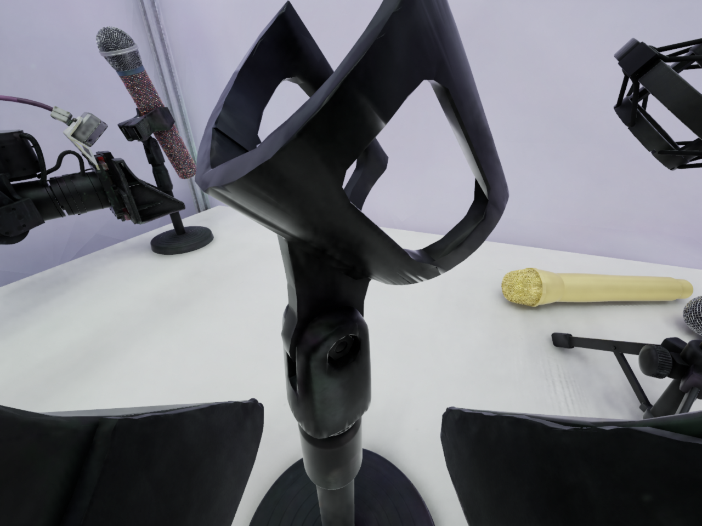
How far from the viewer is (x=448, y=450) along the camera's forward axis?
86 mm

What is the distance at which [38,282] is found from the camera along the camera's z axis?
457 millimetres

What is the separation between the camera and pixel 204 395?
0.270 meters

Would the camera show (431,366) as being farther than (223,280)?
No

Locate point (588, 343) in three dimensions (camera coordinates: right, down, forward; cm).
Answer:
(22.6, 7.7, 27.5)

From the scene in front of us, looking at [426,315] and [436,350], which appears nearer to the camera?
[436,350]

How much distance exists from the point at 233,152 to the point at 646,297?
0.505 meters

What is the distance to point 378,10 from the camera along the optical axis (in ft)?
0.097

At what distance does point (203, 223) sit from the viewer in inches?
26.61

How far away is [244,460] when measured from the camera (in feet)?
0.260

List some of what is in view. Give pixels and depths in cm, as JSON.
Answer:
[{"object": "gold microphone", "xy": [592, 289], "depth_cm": 35.5}, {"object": "red microphone", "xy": [143, 97], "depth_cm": 46.1}, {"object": "black round base stand", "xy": [242, 168], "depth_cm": 3.6}]

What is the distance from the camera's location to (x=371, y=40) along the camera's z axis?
0.028 meters

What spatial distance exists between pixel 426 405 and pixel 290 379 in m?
0.217

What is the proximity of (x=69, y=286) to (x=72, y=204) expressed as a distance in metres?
0.126

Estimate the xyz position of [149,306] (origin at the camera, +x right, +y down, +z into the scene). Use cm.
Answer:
(-27.5, 6.0, 39.4)

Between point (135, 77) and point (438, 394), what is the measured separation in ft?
1.979

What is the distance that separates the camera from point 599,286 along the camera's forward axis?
35.5 centimetres
